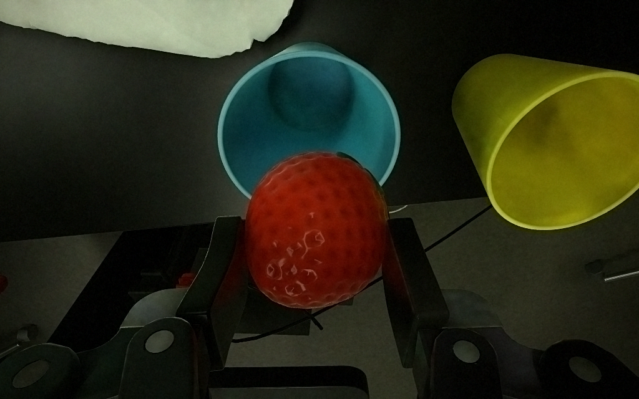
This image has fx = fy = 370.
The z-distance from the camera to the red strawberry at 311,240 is 95 mm.
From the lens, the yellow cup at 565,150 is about 211 mm away.
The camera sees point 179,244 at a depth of 403 mm.
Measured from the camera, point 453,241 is 1256 mm away.
